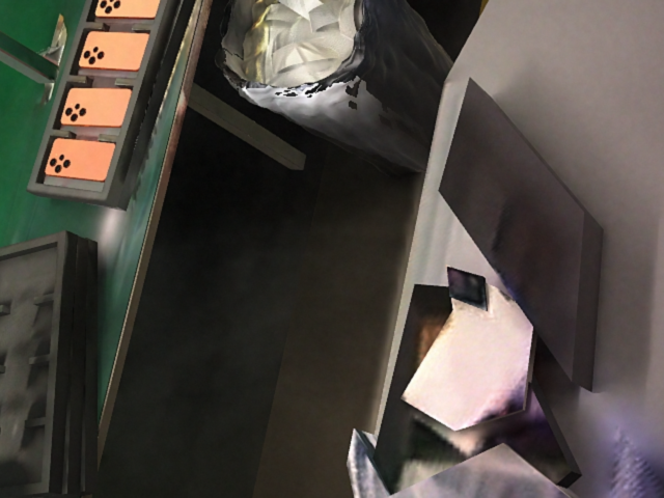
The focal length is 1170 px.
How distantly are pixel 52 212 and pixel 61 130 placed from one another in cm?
16.9

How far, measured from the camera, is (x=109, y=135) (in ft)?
7.32

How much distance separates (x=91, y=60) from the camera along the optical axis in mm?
2326

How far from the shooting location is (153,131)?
2263 millimetres

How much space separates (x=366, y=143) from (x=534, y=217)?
2.933 feet

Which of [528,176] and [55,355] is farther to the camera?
[55,355]

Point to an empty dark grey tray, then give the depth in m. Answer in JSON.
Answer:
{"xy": [6, 438], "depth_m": 2.123}

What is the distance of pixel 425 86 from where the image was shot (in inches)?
98.80

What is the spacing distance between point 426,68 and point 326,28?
266mm

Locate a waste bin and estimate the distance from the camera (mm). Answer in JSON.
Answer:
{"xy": [402, 66], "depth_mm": 2409}

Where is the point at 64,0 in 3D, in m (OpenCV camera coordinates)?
(-0.575, -0.535, 2.517)

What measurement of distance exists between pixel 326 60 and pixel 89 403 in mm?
819

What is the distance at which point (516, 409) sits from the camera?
170.2 cm

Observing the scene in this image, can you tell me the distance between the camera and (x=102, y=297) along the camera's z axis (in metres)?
2.21

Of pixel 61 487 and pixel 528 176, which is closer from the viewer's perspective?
pixel 528 176

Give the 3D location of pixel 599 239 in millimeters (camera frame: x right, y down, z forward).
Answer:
(401, -15, 1763)

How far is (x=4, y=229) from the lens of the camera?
2.41m

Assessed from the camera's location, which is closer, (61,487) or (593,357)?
(593,357)

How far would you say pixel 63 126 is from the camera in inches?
91.82
